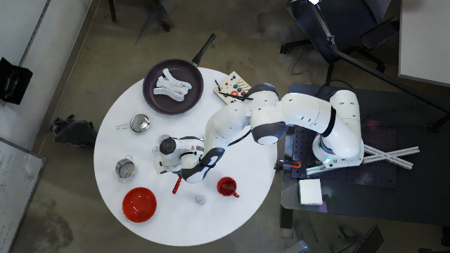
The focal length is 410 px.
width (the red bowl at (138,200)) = 0.16 meters.
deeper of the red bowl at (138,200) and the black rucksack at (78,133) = The black rucksack.
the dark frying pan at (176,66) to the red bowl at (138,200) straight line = 0.72 meters.
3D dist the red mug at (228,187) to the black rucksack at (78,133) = 1.07 meters.
